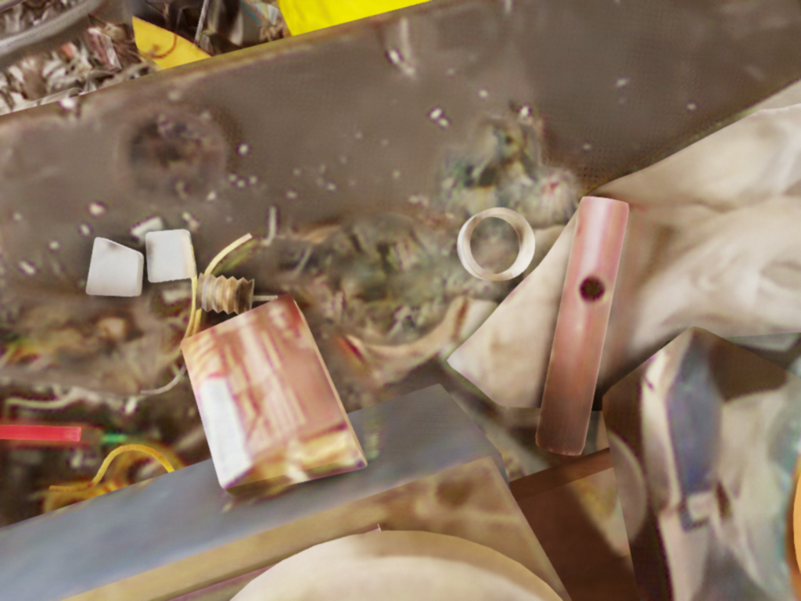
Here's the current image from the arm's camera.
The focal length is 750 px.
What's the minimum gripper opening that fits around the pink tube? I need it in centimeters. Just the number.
2
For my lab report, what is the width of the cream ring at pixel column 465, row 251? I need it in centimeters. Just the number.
3
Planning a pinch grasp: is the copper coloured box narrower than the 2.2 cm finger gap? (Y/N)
N.
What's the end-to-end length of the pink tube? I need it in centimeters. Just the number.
9
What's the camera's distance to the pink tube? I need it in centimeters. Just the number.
27
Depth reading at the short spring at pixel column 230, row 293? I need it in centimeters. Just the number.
28
